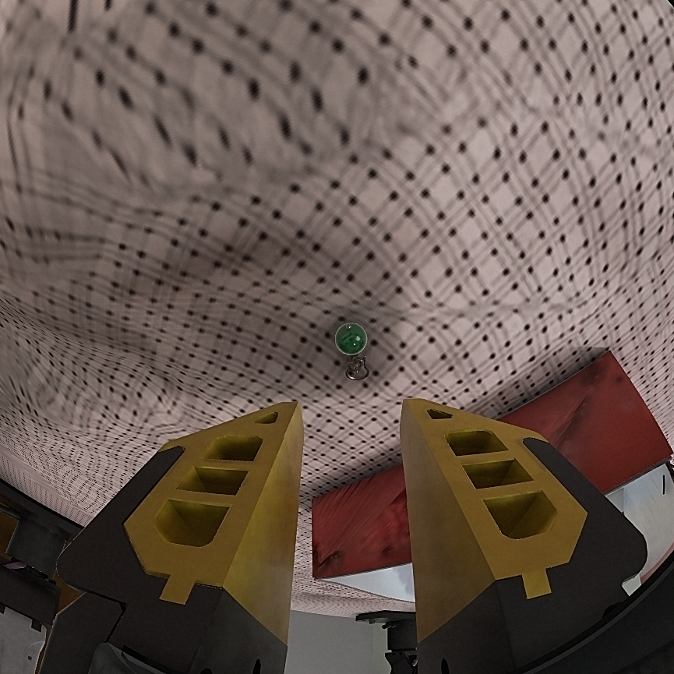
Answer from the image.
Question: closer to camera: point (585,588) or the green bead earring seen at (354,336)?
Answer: point (585,588)

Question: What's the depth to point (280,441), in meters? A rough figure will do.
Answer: approximately 0.07 meters

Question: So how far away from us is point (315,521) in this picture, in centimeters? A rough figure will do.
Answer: approximately 18 centimeters

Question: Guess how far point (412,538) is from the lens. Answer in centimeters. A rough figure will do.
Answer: approximately 8 centimeters

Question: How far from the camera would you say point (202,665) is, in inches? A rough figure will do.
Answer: approximately 1 inch

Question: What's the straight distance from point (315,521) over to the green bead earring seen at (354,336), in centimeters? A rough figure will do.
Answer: approximately 12 centimeters

